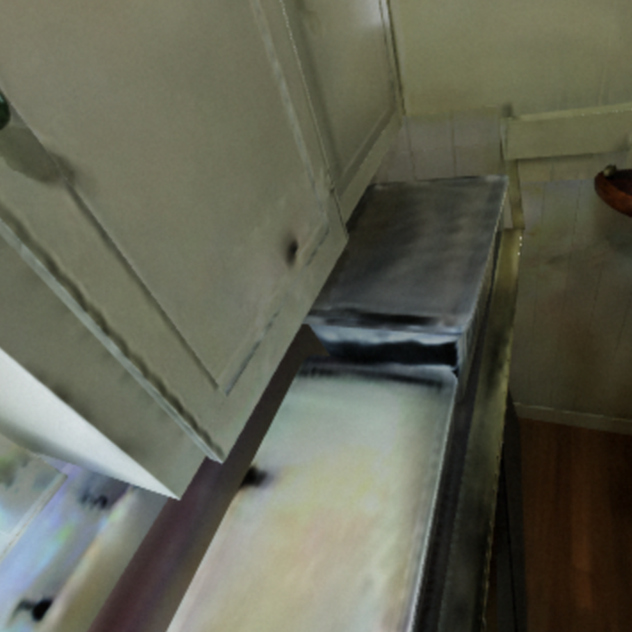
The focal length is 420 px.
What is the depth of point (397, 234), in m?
0.822
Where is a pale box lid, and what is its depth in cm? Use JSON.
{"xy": [324, 561], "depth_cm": 54.9}
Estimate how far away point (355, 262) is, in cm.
79.0
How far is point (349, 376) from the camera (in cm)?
76.5
